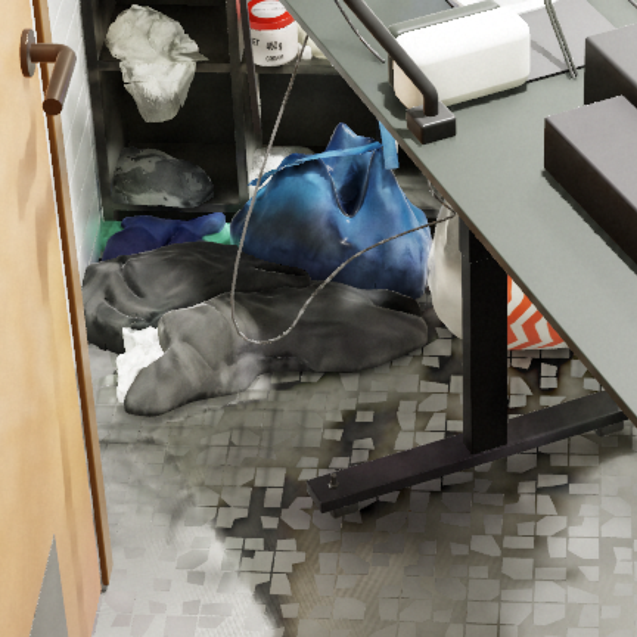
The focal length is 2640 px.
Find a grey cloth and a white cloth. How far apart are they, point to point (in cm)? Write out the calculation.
Grey cloth: at (168, 179), depth ≈ 478.5 cm
White cloth: at (158, 98), depth ≈ 464.3 cm
Offset in the image plane ≈ 13.5 cm
Depth offset = 478.5 - 464.3 = 14.2 cm
Distance = √(offset in the image plane² + depth offset²) = √(13.5² + 14.2²) = 19.6 cm
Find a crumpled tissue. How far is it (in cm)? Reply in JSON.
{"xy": [146, 353], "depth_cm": 449.7}
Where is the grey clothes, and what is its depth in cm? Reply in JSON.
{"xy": [400, 326], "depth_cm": 454.9}
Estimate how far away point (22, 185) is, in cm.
342.9
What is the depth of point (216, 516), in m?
4.225
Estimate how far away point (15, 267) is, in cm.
339.0
